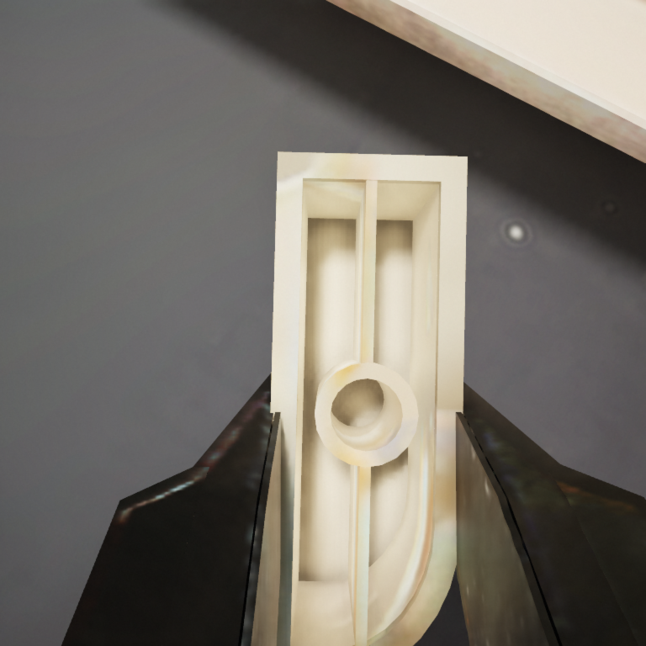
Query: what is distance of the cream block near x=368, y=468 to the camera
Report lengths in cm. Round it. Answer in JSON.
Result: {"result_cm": 7}
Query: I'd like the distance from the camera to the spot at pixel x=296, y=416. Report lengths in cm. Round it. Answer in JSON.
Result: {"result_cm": 7}
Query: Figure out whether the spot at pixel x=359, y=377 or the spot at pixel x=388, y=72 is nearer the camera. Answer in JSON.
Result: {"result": "spot at pixel x=359, y=377"}
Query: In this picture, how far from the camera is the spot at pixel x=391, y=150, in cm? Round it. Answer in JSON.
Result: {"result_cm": 18}
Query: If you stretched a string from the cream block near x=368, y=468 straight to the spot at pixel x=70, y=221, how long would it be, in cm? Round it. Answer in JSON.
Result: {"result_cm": 14}
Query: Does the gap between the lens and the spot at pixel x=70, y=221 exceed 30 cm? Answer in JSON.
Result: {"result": false}
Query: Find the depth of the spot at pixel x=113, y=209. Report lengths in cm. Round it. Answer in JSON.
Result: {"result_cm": 18}
